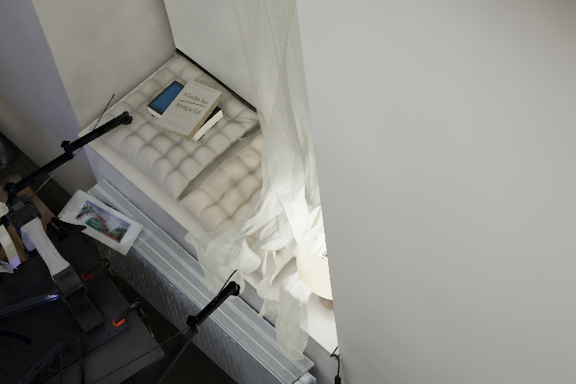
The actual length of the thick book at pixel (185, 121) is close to 0.21 m.
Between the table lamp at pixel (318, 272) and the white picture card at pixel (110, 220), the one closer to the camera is the table lamp.
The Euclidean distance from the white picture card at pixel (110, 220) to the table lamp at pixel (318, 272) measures 1.03 m.
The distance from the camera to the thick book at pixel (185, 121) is 4.19 m.
